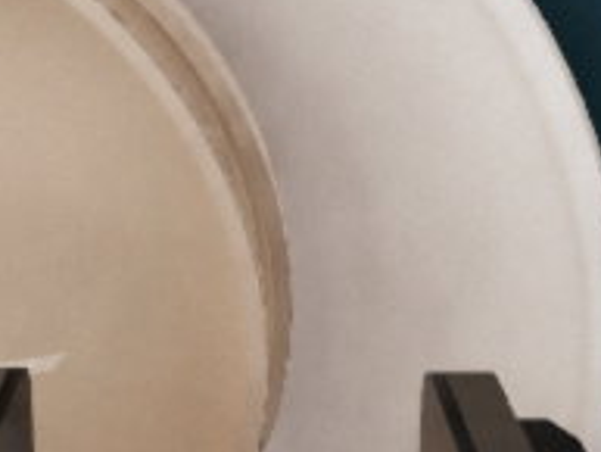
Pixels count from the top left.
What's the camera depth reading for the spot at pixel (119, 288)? 237 mm.
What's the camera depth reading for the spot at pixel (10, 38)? 226 mm.
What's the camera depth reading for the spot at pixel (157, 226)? 230 mm.
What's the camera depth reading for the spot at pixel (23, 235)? 239 mm.
